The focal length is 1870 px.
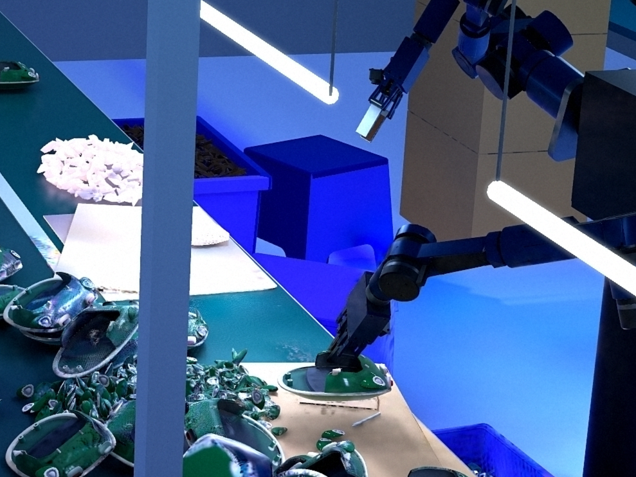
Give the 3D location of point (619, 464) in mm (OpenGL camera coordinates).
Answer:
(519, -389, -3221)

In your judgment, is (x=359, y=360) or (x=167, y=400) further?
(x=359, y=360)

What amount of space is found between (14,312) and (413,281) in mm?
853

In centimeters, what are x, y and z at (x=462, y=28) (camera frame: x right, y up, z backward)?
(27.2, 39.7, -353.5)

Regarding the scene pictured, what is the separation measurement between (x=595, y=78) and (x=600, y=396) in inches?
21.55

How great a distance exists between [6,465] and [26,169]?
5.152 feet

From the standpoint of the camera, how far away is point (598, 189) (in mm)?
3163

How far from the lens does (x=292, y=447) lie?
2.93 meters

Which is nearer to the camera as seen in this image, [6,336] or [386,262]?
[386,262]

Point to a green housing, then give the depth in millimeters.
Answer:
[350, 384], 2936 millimeters

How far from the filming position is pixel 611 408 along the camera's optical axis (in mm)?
3204

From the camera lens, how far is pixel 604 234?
2568 millimetres

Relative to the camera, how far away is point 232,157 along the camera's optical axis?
15.889 ft

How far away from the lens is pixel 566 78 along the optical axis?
3318mm

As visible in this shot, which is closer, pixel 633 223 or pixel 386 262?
pixel 633 223

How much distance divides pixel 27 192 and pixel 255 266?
0.67 m

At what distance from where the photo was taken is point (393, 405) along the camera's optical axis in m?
3.11

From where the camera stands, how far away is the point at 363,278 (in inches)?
114.94
